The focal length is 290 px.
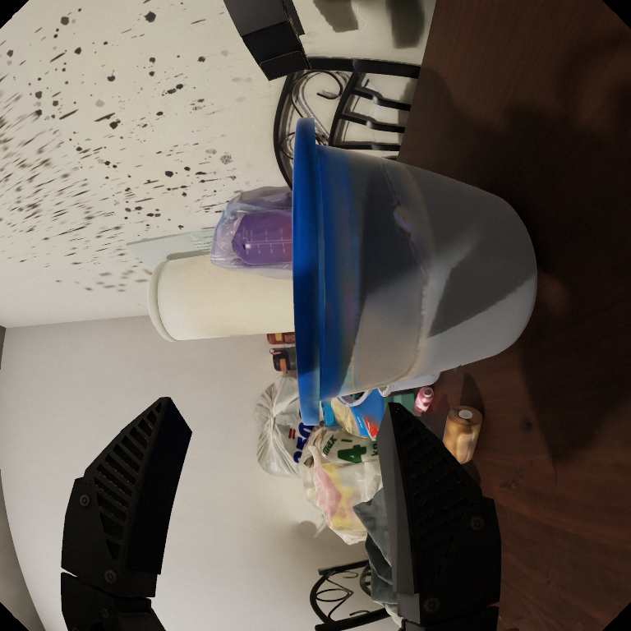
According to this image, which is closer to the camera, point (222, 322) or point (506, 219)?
point (506, 219)

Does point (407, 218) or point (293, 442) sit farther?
point (293, 442)

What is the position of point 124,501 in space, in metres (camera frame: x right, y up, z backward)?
(-0.060, -0.059, -0.066)

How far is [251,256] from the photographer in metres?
0.517

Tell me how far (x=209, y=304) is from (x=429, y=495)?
2.041 ft

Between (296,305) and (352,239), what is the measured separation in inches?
1.65

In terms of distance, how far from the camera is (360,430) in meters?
0.463

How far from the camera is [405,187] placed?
5.23 inches

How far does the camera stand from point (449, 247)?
0.428 feet

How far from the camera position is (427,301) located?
0.431ft

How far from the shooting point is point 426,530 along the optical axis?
0.205 ft

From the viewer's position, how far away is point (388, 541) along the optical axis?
0.849 feet

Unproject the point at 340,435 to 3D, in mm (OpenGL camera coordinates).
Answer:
(51, -247, -567)

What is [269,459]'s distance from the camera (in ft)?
2.616

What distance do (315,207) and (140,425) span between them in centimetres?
9.9

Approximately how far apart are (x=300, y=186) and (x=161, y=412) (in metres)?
0.094
